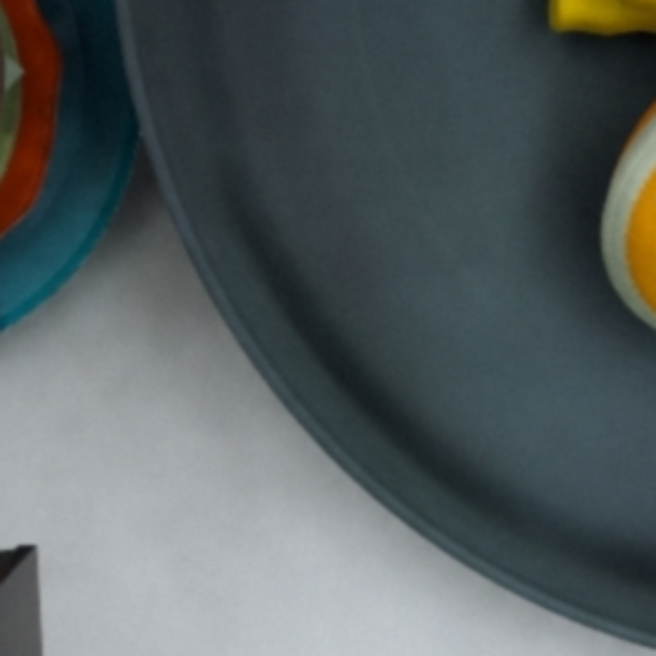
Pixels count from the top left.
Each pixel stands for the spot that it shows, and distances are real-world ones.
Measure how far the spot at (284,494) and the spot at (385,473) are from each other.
4.1 centimeters.
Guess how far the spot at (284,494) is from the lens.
26.9 centimeters.
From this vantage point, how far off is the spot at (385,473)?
23.3 centimeters.
